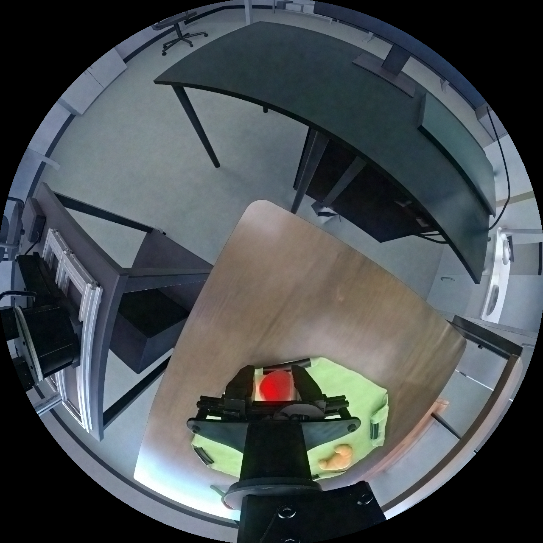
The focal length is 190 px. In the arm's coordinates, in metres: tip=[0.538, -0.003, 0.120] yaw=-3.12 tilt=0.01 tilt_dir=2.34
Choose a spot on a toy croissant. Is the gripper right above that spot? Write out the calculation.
Toy croissant: at (347, 452)
Where the gripper would land: (272, 353)
Offset right in the image ≈ 0.114 m
Offset up in the image ≈ -0.186 m
Image right, in the arm's axes = (cos(yaw), sin(yaw)) = (cos(-3.12), sin(-3.12)) = (-1.000, -0.022)
Image up, in the arm's axes = (-sin(yaw), cos(yaw)) = (0.022, -1.000)
Move = offset right · image right + offset up · image up = 0.114 · (-1.000, -0.022) + (-0.186) · (0.022, -1.000) = (-0.118, 0.183) m
New position = tip + move = (0.538, -0.003) + (-0.118, 0.183) = (0.420, 0.180) m
Distance to move = √((-0.118)² + 0.183²) = 0.218 m
Lined up (within 0.02 m)? 0.218 ≥ 0.02, so no
